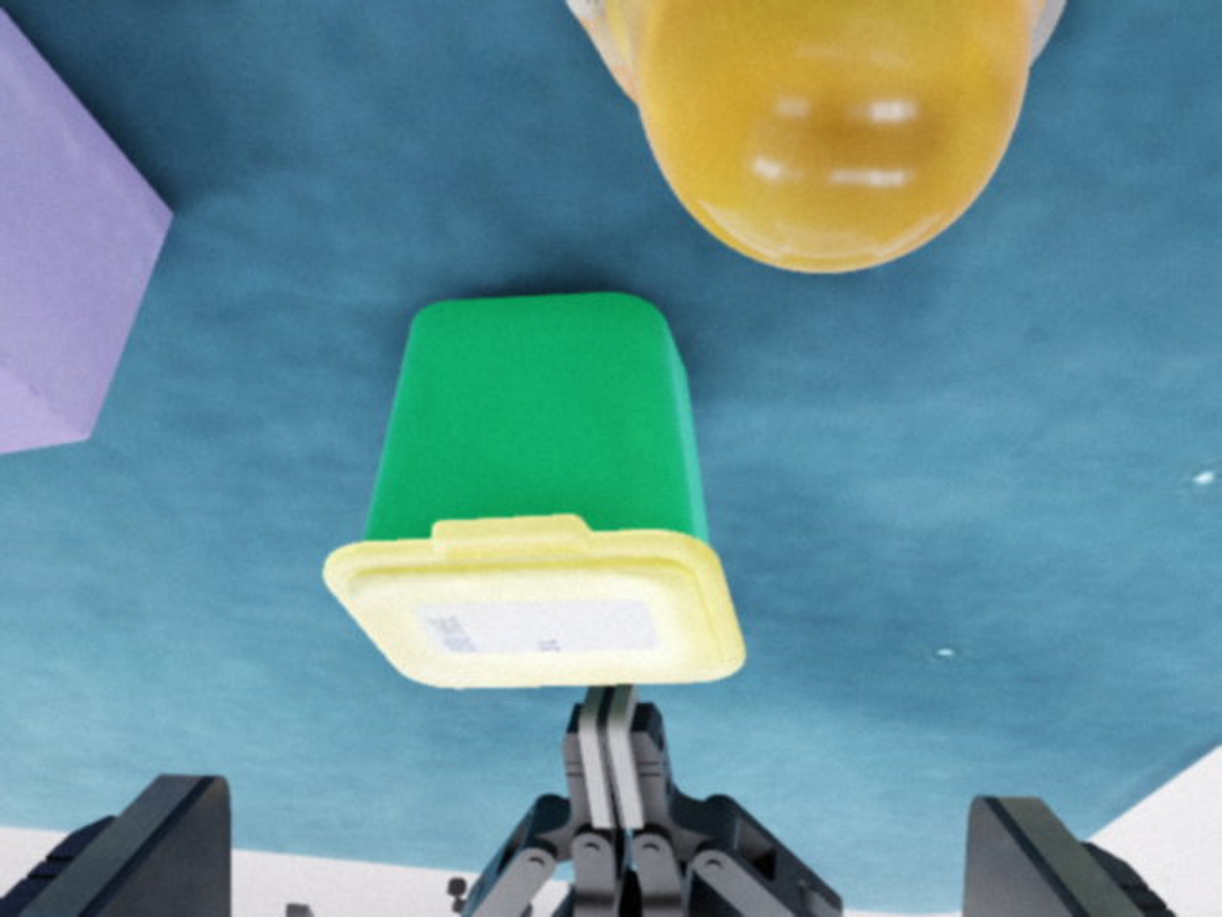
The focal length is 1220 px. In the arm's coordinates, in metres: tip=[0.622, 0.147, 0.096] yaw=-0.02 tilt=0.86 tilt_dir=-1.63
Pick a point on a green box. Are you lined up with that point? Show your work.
Green box: at (606, 528)
Going straight down, the gripper lands at: (648, 138)
Error right in the image ≈ -0.004 m
Error up in the image ≈ -0.078 m
Image right, in the arm's axes = (cos(yaw), sin(yaw)) = (cos(-0.02), sin(-0.02)) = (1.000, -0.020)
Image up, in the arm's axes = (-sin(yaw), cos(yaw)) = (0.020, 1.000)
Move = error right · image right + error up · image up = -0.004 · (1.000, -0.020) + (-0.078) · (0.020, 1.000) = (-0.006, -0.078) m
Goal = tip + move = (0.622, 0.147) + (-0.006, -0.078) = (0.616, 0.069) m
Distance to move = √((-0.006)² + (-0.078)²) = 0.078 m
Lined up (within 0.02 m)? 0.078 ≥ 0.02, so no
